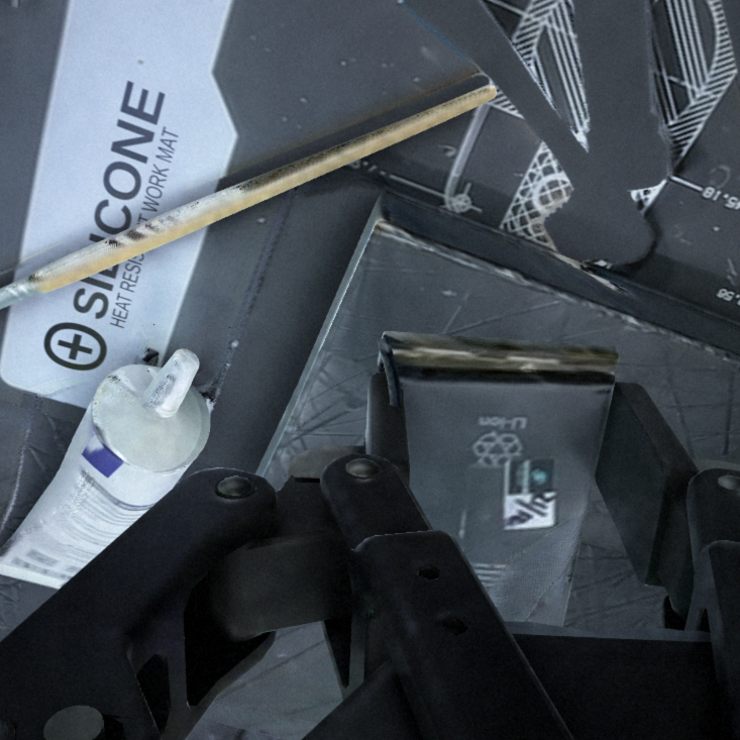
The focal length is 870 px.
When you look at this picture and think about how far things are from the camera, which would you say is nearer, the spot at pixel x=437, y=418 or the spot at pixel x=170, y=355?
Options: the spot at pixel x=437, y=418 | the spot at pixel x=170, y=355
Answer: the spot at pixel x=437, y=418
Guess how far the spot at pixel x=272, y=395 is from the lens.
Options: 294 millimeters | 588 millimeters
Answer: 294 millimeters
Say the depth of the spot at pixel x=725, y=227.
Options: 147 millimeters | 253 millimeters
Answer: 253 millimeters
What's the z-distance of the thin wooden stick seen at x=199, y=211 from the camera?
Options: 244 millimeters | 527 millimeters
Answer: 244 millimeters
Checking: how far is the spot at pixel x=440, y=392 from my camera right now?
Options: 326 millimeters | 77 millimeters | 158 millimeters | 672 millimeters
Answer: 158 millimeters
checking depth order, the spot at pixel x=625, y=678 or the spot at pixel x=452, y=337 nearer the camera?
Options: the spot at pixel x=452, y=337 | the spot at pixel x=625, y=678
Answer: the spot at pixel x=625, y=678
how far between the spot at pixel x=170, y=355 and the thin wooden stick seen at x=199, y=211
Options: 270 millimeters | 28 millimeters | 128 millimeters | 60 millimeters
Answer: 60 millimeters
